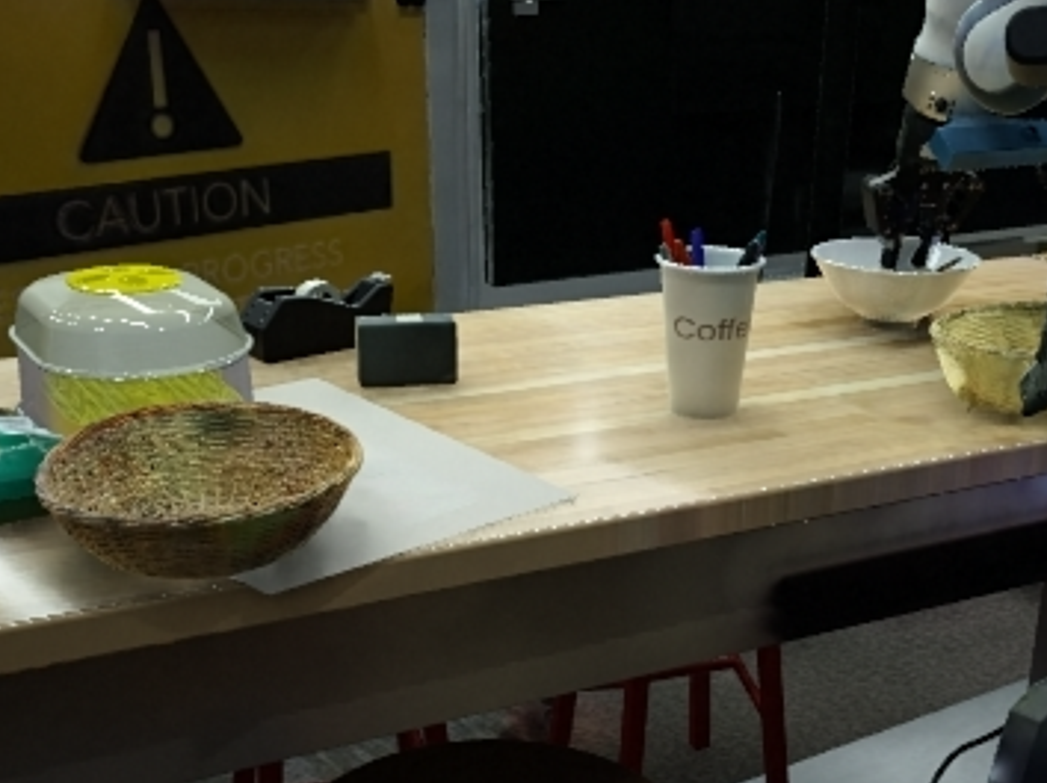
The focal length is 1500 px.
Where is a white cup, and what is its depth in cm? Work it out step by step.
Location: (696, 338)
Edge pixels: (711, 248), (711, 419)
Apparent size = 419 - 248 = 171 px
Physical size ≈ 15.0 cm
Distance = focal length * physical size / apparent size = 1500 * 15.0 / 171 = 131.6 cm
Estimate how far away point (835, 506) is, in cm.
115.9
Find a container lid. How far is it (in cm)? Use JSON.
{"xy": [107, 329], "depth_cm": 110.6}
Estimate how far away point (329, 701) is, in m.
1.05
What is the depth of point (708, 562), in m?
1.17
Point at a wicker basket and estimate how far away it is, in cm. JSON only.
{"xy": [235, 444], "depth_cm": 107.3}
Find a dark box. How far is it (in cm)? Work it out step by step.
Location: (418, 353)
Edge pixels: (355, 353), (457, 348)
Apparent size = sqrt((457 - 355)^2 + (353 - 348)^2) = 102 px
Physical size ≈ 9.1 cm
Distance = focal length * physical size / apparent size = 1500 * 9.1 / 102 = 133.8 cm
